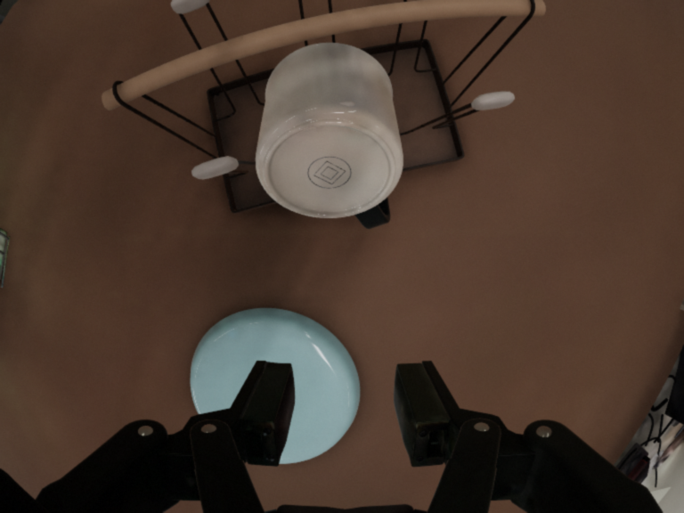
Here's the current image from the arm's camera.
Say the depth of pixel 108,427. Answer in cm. 36
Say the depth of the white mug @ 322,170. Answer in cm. 19
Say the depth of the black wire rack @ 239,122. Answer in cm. 32
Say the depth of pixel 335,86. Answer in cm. 17
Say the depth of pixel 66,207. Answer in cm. 33
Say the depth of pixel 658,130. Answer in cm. 33
